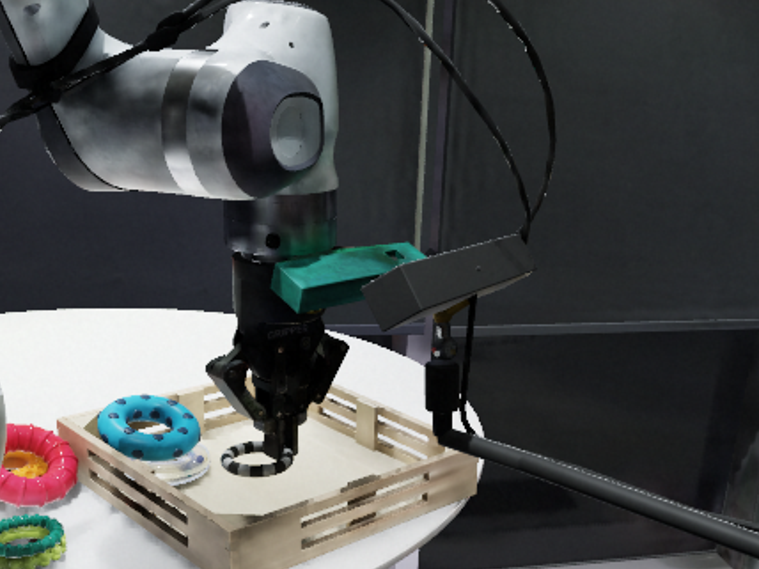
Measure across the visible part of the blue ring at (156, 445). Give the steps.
True size ~ 9.5 cm
Opposite edges: (97, 428), (199, 428)
Apparent size = 199 - 97 = 102 px
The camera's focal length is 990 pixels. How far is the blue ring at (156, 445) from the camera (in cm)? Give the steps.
Depth = focal length * true size / apparent size = 990 * 9.5 / 102 = 92.2 cm
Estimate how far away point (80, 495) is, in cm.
92.5
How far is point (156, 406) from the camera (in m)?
0.987
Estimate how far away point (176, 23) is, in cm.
62.1
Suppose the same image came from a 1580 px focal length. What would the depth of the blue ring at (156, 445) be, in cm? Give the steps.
Depth = focal length * true size / apparent size = 1580 * 9.5 / 102 = 147.2 cm
